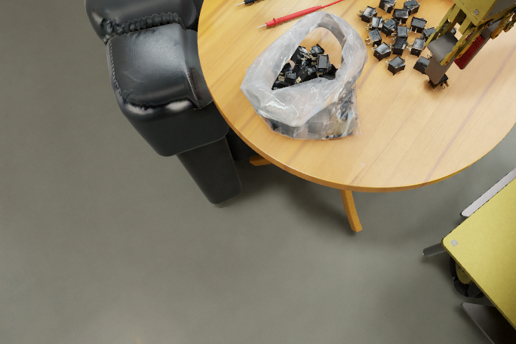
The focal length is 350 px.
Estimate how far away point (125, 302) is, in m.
0.920
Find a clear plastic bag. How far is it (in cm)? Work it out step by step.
Location: (268, 85)
Endpoints: (298, 139), (309, 13)
Apparent span = sqrt((309 - 298)^2 + (139 - 13)^2) = 126 px
True span ≈ 15.5 cm
Depth = focal length * true span / apparent span = 350 * 15.5 / 126 = 43.1 cm
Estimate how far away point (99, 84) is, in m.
1.114
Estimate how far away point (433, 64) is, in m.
0.440
